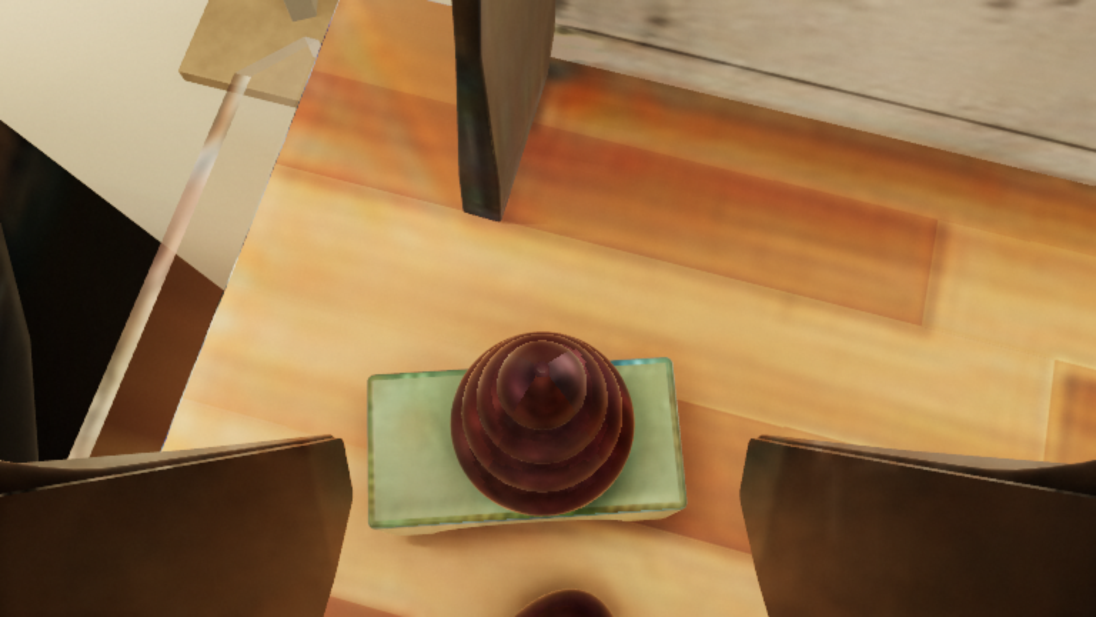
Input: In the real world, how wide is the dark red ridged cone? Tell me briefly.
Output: The span of the dark red ridged cone from edge to edge is 34 millimeters.
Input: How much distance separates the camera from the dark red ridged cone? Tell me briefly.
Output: Measured from the camera, the dark red ridged cone is 134 millimeters away.
